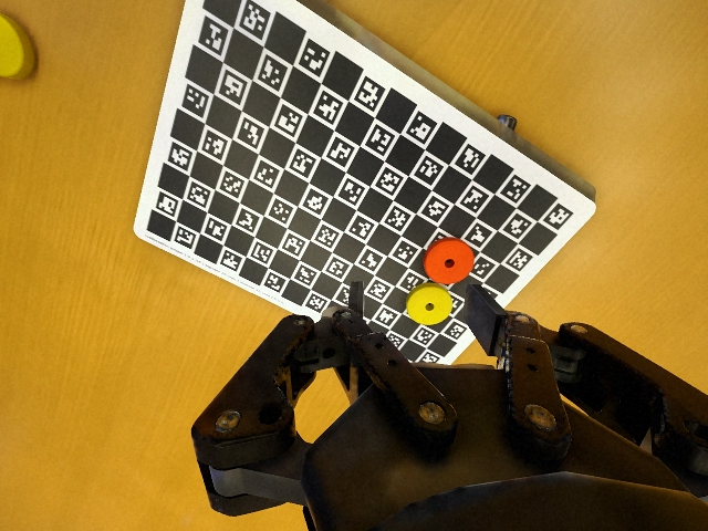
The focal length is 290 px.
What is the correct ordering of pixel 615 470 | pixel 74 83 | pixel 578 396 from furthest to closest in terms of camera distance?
1. pixel 74 83
2. pixel 578 396
3. pixel 615 470

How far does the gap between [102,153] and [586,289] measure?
16.26 inches

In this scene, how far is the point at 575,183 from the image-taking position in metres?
0.203

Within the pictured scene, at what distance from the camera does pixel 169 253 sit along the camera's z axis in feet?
0.823

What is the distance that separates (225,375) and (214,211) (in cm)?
17.4

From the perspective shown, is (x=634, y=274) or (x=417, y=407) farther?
(x=634, y=274)

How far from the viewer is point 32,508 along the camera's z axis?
15.37 inches

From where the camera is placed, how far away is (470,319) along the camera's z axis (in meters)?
0.155

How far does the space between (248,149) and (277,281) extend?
0.346 feet

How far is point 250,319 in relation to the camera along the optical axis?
272 millimetres

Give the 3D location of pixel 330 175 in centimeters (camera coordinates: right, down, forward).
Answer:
(-1.7, -6.5, 20.8)

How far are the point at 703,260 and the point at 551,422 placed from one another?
0.985 feet

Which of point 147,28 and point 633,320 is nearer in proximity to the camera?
point 147,28

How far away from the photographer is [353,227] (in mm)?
223

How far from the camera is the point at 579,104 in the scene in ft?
0.659

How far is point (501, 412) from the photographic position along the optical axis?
0.249 ft

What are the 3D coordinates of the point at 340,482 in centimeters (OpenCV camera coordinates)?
(-0.3, 4.5, 5.9)
